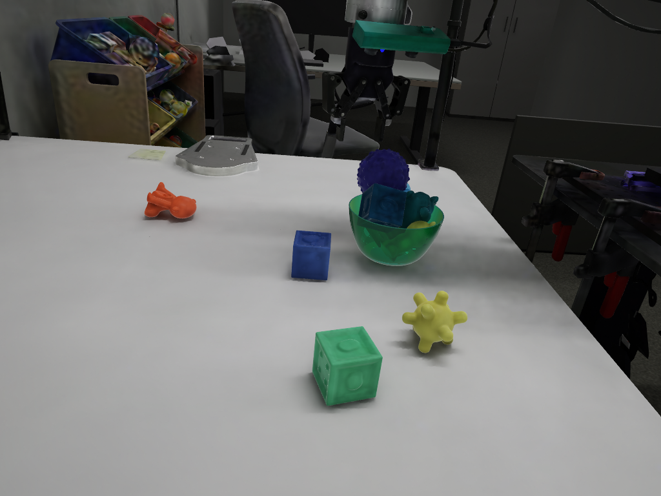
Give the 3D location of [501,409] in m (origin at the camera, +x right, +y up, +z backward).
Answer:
(0.178, -0.169, -0.506)

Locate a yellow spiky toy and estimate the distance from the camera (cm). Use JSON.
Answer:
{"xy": [431, 320], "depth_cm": 56.1}

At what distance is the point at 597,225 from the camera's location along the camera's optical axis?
0.73 meters

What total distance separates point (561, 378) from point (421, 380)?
0.17 m

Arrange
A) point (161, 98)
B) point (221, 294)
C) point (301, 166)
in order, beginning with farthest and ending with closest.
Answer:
point (161, 98) → point (301, 166) → point (221, 294)

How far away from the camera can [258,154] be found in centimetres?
126.3

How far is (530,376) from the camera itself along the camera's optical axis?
1.827ft

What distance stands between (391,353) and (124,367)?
29.6 cm

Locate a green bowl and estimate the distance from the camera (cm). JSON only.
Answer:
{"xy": [385, 245], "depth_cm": 71.7}

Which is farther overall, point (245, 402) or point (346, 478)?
point (245, 402)

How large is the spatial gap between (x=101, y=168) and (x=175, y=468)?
835 mm

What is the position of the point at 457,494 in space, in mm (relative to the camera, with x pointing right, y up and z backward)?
(108, -209, -412)

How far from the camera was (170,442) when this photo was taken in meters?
0.43

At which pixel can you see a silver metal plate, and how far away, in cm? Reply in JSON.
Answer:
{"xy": [235, 155], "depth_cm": 116.6}

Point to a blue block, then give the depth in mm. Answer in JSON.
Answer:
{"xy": [311, 266], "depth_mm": 703}

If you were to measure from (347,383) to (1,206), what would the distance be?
0.72 meters

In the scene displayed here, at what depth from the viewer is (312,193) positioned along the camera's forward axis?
1.03 meters

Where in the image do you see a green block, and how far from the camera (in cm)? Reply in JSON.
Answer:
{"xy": [350, 361], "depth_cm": 47.2}

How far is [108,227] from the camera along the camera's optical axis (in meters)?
0.81

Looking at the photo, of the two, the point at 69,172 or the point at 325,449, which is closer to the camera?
the point at 325,449

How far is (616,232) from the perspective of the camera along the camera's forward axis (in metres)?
0.69

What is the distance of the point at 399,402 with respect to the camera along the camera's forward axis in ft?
1.65
